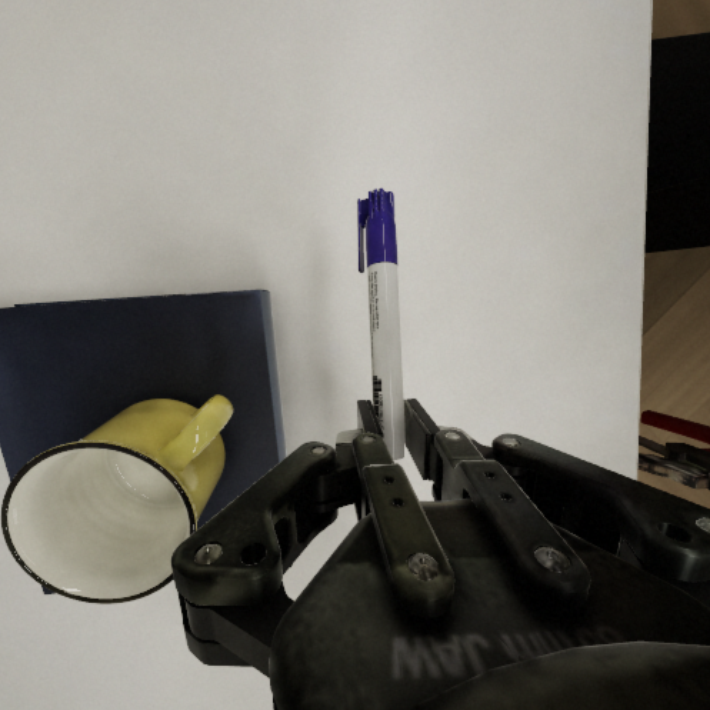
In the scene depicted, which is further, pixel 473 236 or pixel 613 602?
pixel 473 236

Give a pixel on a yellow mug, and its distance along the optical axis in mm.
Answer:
[116,533], 204 mm

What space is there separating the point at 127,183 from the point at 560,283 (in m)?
0.374

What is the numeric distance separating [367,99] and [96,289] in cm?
26.5

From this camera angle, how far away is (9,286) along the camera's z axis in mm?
244

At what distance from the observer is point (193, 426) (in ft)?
0.565

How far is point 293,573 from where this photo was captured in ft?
1.087

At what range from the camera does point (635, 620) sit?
6.2cm

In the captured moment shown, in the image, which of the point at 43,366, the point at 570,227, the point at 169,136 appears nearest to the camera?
the point at 43,366

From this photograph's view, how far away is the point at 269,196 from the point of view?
0.859 ft

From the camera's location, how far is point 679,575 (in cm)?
7.7

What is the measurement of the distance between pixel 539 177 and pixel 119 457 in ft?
1.330

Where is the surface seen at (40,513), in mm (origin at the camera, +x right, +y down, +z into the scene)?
(-177, 88, 168)

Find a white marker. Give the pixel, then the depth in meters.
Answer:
[386,352], 0.156 meters

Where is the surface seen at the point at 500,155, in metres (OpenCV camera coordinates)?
(0.116, -0.165, 0.284)

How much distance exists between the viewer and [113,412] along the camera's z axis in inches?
9.16

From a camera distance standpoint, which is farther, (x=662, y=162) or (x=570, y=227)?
(x=662, y=162)

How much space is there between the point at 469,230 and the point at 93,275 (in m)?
0.315

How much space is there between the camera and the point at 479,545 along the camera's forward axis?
0.254 ft
